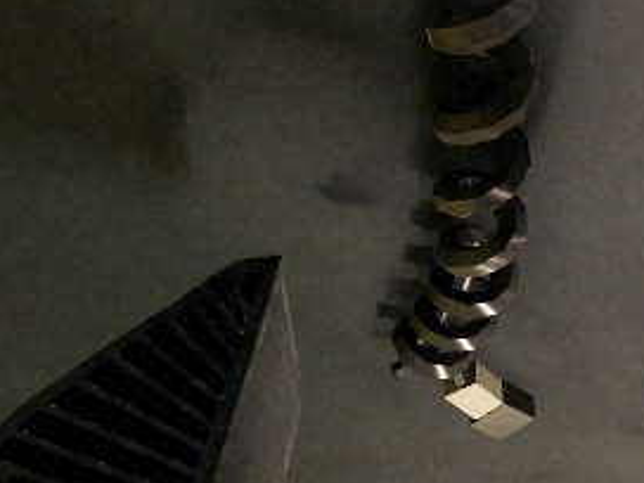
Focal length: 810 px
Is distance camera to the point at (417, 477) smaller than 46 cm? Write 1 for yes and 0 for no.

1

Say the depth of the point at (628, 353).

17.2 cm

The point at (401, 62) is it farther from camera than the point at (564, 448)? Write 1 for yes and 0 for no.

0

Depth-wise, the point at (297, 311) or the point at (60, 417): which comes first?

The point at (60, 417)

The point at (443, 403) is how far from the camera?

19.3 cm

